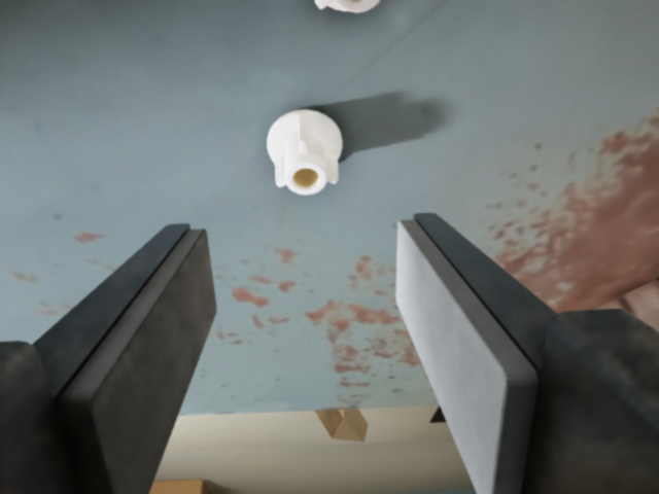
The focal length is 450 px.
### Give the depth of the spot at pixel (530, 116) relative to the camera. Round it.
14 cm

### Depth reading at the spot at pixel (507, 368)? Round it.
4 cm

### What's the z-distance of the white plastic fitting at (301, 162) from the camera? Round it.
13 cm

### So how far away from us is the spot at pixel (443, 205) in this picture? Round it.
17 cm

